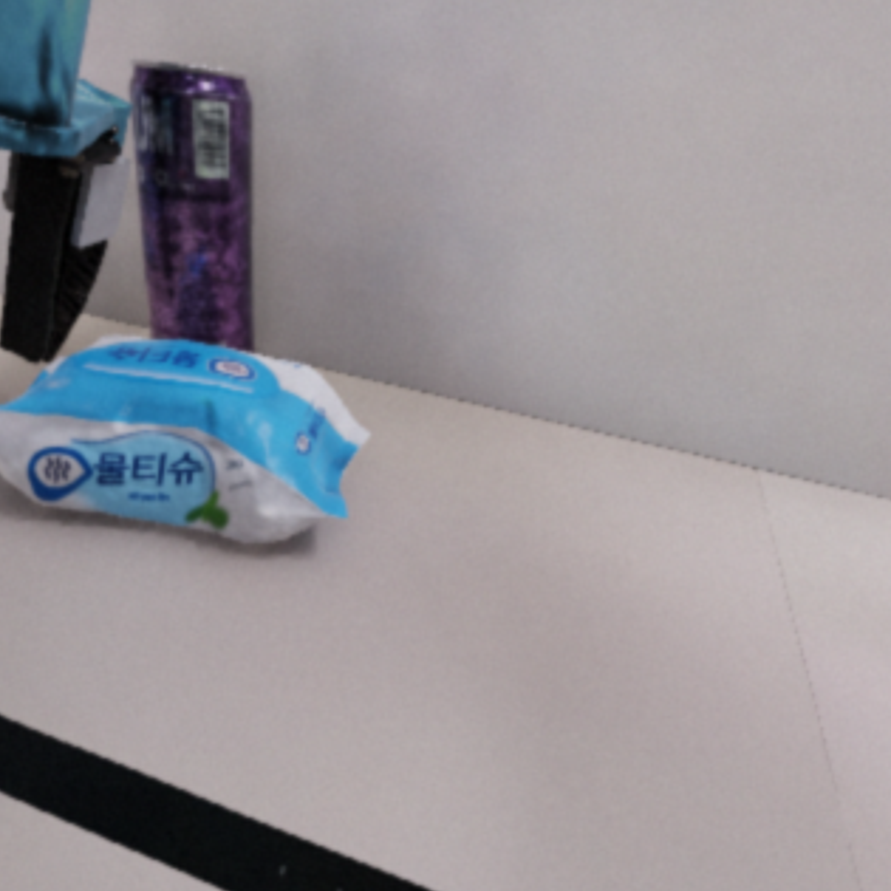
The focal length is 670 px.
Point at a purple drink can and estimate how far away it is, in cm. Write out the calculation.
Position in the image: (193, 193)
Opposite edges: (139, 206), (253, 206)
Size in the image = 253 - 139 = 114 px
Physical size ≈ 5.4 cm
Depth = focal length * physical size / size in the image = 670 * 5.4 / 114 = 31.7 cm
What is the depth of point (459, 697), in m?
0.20
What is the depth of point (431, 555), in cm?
26.7
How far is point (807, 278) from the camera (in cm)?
32.5
